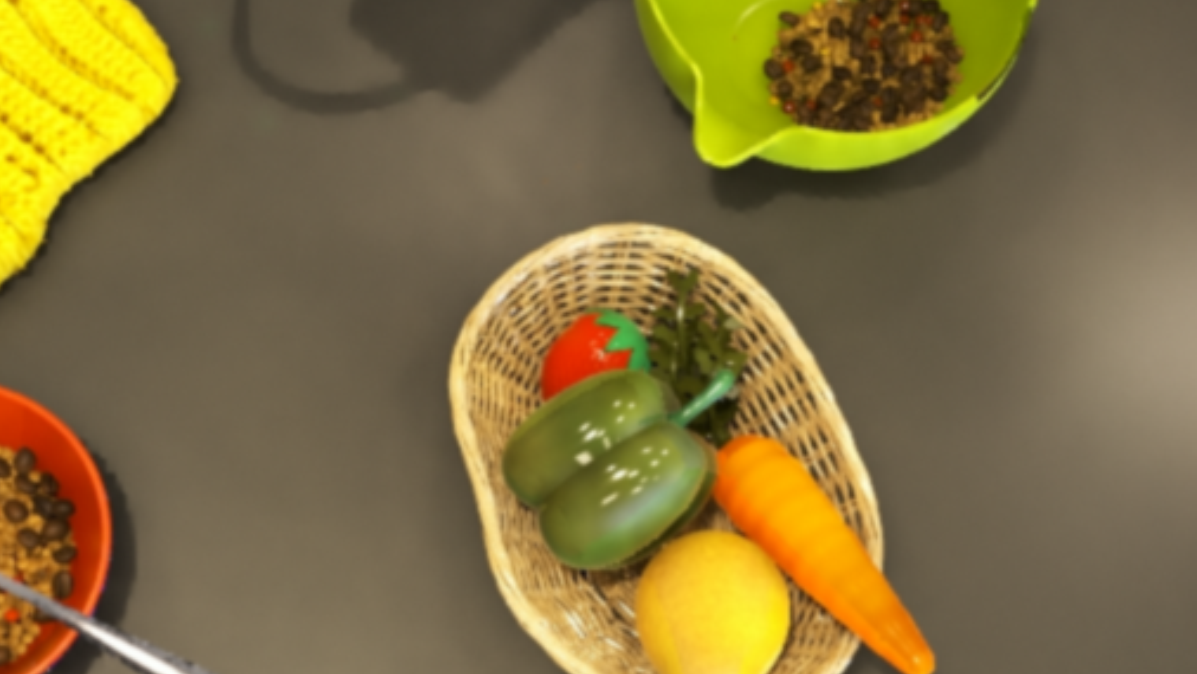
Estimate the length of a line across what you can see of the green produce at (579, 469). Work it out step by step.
True size ≈ 9.3 cm
Edge pixels: (501, 469), (718, 469)
Size in the image = 718 - 501 = 217 px
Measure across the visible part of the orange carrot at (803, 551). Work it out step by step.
True size ≈ 3.4 cm
Edge pixels: (781, 569), (844, 519)
Size in the image = √((844 - 781)² + (569 - 519)²) = 80 px
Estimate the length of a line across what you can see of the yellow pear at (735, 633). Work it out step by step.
True size ≈ 6.3 cm
Edge pixels: (655, 670), (789, 610)
Size in the image = √((789 - 655)² + (670 - 610)²) = 147 px
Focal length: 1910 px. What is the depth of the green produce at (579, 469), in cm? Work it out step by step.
Distance from the camera = focal length · true size / size in the image = 1910 · 9.3 / 217 = 81.9 cm
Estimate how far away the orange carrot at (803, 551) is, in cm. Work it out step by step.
Distance from the camera = focal length · true size / size in the image = 1910 · 3.4 / 80 = 81.2 cm
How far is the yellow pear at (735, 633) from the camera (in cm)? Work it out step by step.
Distance from the camera = focal length · true size / size in the image = 1910 · 6.3 / 147 = 81.9 cm
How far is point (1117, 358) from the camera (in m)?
0.910
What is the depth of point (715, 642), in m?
0.761
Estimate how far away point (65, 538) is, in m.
0.822
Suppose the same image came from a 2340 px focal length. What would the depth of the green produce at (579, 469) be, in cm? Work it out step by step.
Distance from the camera = focal length · true size / size in the image = 2340 · 9.3 / 217 = 100.3 cm
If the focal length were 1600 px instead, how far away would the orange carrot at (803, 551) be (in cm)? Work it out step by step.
Distance from the camera = focal length · true size / size in the image = 1600 · 3.4 / 80 = 68.0 cm
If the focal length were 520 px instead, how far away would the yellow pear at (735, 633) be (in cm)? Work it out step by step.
Distance from the camera = focal length · true size / size in the image = 520 · 6.3 / 147 = 22.3 cm
